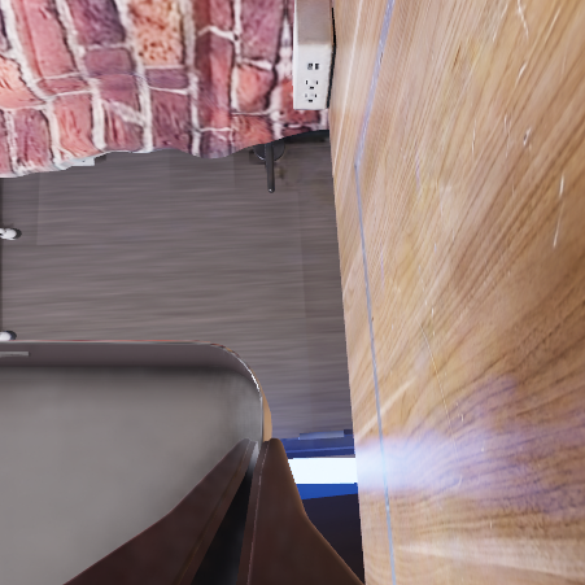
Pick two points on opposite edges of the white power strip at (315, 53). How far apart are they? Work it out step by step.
Physical span ≈ 5.1 cm
Edges: (293, 53), (335, 54)
Span in the image = √((335 - 293)² + (54 - 53)²) = 42 px
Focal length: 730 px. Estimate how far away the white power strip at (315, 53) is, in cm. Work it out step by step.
Depth = focal length · physical span / span in the image = 730 · 5.1 / 42 = 88.6 cm
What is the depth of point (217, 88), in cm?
105.7
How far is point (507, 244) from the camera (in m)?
0.283
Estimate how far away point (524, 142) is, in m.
0.261
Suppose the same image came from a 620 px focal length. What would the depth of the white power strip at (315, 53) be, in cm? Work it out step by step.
Depth = focal length · physical span / span in the image = 620 · 5.1 / 42 = 75.3 cm
